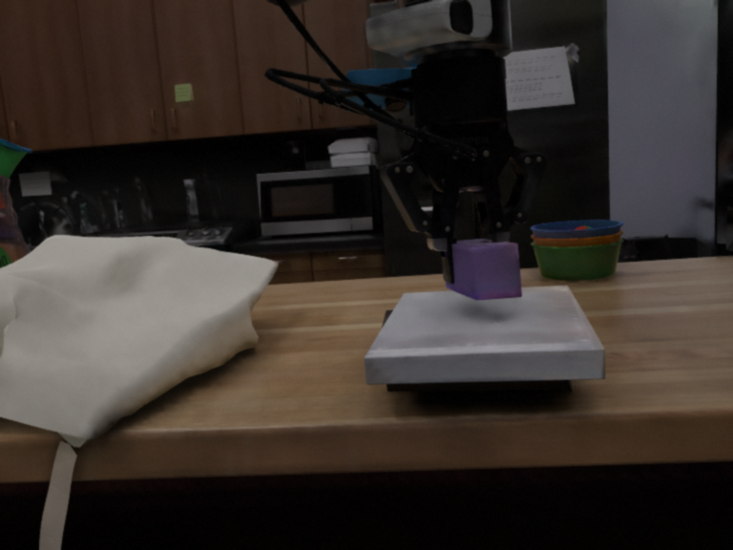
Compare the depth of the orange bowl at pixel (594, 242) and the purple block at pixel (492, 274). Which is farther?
orange bowl
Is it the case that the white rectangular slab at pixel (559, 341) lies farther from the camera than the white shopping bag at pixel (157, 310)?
Nope
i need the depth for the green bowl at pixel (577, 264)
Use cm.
88.8
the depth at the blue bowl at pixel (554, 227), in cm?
98.5
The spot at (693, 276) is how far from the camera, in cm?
86.8
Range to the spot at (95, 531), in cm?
52.1
